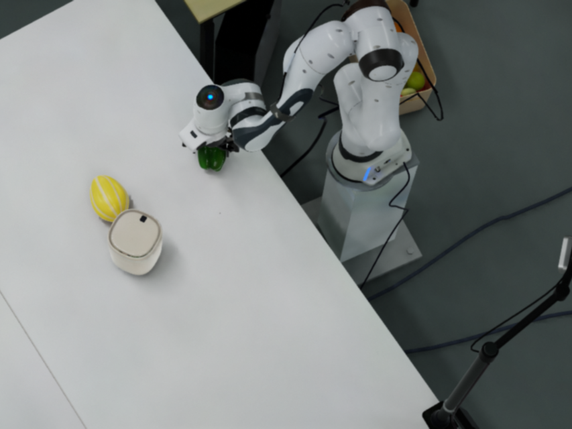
[request] closest to cam between the white garbage bin @ column 148, row 233 and point column 192, row 31?
[reply] Pretty sure it's the white garbage bin @ column 148, row 233.
[request] How far back from the lens is the yellow striped melon @ column 116, row 196? Round it.
[reply] Approximately 417 centimetres.
[request] I want to know how far point column 177, row 249 is from the camera. Round it.
[reply] Around 422 centimetres.
[request] What is the distance between the camera and point column 118, row 375? Round it.
[reply] Estimated at 408 centimetres.
[request] I need to know if point column 389, row 421 is closer than 900 centimetres to the camera.
[reply] yep
[request] Compute the depth of point column 381, row 135 in camera coordinates. Round it.
[reply] Roughly 409 centimetres from the viewpoint.
